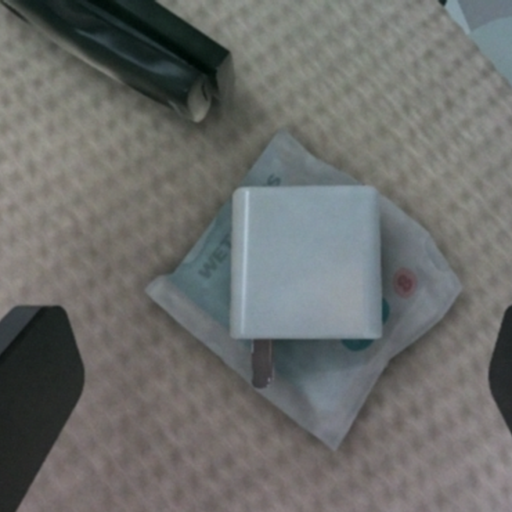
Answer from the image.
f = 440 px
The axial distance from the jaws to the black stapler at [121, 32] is 11cm.
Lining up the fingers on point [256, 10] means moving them 2cm left and 6cm up.
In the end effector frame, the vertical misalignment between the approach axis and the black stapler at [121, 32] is 5cm up.
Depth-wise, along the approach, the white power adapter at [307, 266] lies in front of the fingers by 5cm.
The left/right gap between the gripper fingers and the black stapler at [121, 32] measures 6cm left.
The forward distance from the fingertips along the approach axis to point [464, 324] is 8cm.
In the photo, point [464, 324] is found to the right of the gripper.
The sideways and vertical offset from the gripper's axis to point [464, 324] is 7cm right and 6cm down.
